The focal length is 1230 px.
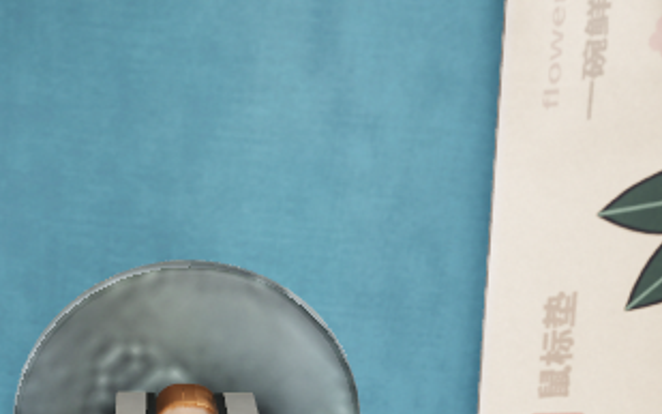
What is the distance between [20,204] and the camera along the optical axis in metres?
0.32

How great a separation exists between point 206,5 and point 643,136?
0.12 metres

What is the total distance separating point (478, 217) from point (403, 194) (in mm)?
21

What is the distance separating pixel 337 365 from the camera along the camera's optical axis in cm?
21.9

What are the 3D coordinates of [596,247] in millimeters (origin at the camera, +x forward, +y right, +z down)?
(341, 69, 11)

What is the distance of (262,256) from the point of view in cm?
33.1

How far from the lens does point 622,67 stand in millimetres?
329

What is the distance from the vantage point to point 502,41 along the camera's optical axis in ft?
1.06

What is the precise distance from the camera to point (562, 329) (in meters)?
0.35

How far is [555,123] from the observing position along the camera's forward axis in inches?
13.00

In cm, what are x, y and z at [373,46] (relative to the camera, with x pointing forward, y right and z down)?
(32.0, 1.0, -4.1)

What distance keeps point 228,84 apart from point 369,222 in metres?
0.05

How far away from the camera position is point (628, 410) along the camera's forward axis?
35.6 centimetres

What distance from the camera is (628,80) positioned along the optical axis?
0.33 meters

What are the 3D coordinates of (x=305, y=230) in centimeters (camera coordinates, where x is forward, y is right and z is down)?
(33.0, -0.7, 0.6)
